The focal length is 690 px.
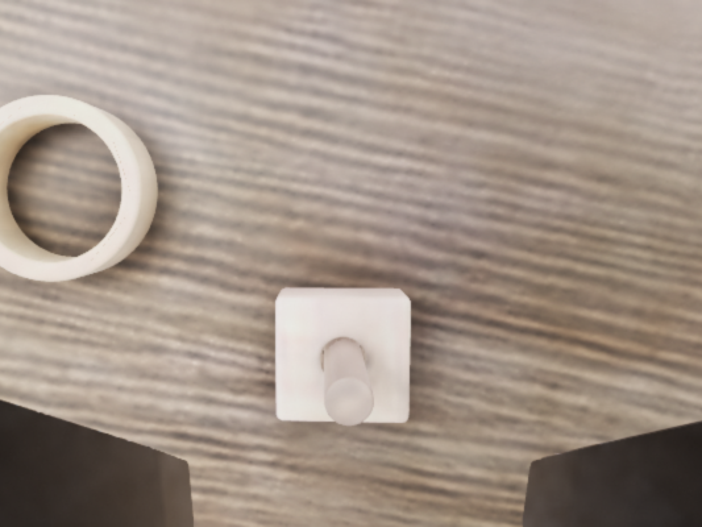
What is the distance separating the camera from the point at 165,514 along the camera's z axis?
0.263 ft

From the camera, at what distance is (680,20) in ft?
0.55

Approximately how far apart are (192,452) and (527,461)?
0.272ft

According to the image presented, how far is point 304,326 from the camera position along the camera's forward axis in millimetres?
153

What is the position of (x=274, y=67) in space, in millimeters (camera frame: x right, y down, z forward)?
(-18, -46, 164)

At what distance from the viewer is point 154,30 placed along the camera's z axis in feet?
0.53

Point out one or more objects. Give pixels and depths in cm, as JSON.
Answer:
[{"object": "thin peg", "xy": [343, 360], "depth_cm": 13.3}]

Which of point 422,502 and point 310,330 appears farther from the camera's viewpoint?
point 422,502

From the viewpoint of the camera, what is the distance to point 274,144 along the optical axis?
16.5cm

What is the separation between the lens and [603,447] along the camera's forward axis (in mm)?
72

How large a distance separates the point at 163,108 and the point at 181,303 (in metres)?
0.05

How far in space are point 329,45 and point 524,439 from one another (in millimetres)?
107

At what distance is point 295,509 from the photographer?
17.3 centimetres

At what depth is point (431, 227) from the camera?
168 mm

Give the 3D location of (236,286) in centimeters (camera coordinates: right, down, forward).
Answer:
(-2.8, 0.6, 16.8)

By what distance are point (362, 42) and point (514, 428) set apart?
0.10 metres
